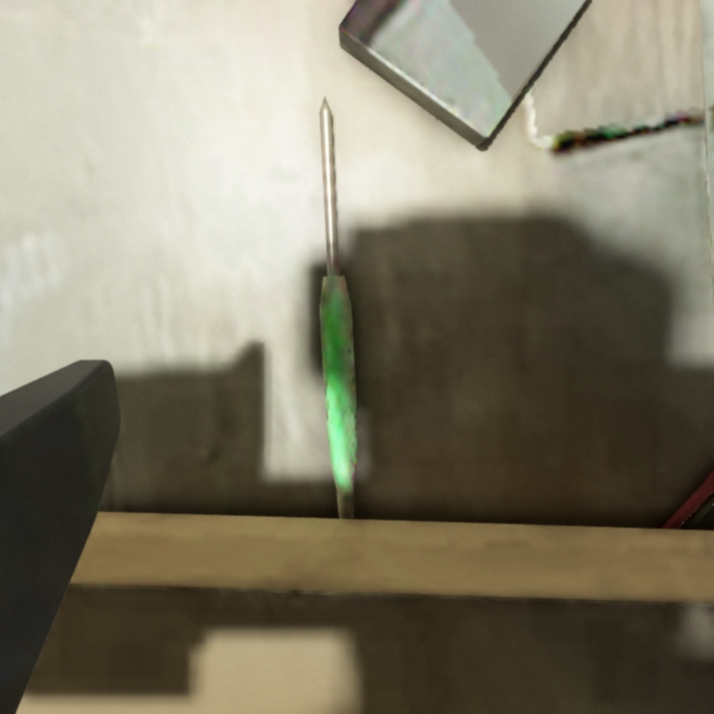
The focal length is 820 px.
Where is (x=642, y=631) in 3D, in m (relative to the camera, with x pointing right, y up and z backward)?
(0.059, -0.057, -0.170)

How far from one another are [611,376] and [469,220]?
5.5 centimetres

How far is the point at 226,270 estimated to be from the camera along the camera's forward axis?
20.8 centimetres

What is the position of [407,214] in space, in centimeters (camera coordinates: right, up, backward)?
(1.3, 3.6, -20.6)

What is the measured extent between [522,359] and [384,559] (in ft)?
0.209

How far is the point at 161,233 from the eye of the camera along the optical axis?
0.206 meters

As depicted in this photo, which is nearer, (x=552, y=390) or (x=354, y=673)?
(x=354, y=673)

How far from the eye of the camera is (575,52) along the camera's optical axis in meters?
0.200

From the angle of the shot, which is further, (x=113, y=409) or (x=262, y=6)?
(x=262, y=6)

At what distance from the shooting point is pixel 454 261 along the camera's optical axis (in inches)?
8.17

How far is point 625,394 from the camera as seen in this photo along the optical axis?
21.3 centimetres

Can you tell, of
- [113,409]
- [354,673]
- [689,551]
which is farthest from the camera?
[689,551]

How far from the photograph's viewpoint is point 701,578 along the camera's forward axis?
180 mm

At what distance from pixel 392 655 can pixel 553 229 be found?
110 mm

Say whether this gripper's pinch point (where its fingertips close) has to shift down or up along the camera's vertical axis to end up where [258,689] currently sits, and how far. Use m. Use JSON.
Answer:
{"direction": "down", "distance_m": 0.065}

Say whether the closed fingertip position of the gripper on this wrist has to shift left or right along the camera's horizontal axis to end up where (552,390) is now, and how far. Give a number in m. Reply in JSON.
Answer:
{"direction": "right", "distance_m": 0.041}

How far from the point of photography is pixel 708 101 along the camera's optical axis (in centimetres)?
22.2

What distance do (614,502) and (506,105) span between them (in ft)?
0.352

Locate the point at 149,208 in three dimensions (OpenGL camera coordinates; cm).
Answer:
(-5.2, 3.7, -20.5)

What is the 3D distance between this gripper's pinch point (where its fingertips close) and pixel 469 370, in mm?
102

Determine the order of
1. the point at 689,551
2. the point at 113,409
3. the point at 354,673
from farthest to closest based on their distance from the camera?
the point at 689,551
the point at 354,673
the point at 113,409

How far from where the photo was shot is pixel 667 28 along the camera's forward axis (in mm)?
199

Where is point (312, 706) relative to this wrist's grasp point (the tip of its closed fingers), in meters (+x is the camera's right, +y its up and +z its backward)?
(-0.019, -0.069, -0.061)

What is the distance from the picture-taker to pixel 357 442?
215mm

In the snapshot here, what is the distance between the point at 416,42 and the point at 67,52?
0.086 metres

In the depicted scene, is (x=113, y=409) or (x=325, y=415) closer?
(x=113, y=409)

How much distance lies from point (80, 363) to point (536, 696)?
12.2 cm
